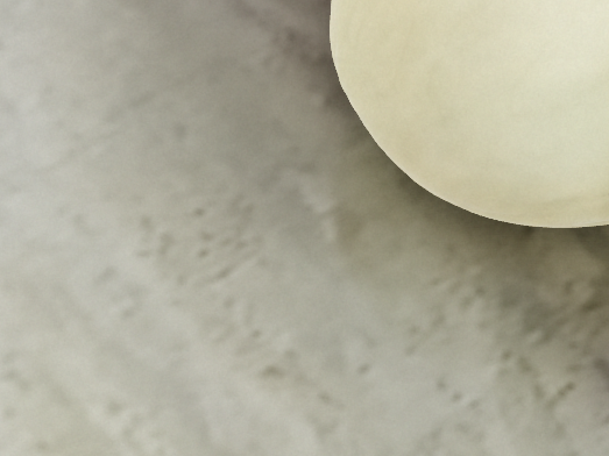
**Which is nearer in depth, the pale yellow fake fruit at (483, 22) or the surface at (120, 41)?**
That's the pale yellow fake fruit at (483, 22).

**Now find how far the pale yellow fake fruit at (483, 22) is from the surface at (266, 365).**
Around 6.4 centimetres, point to point.

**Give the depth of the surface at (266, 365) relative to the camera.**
Estimated at 33.9 centimetres.

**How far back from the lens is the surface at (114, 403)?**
Roughly 33.7 centimetres.

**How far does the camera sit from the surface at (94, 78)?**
Its depth is about 35.9 centimetres.

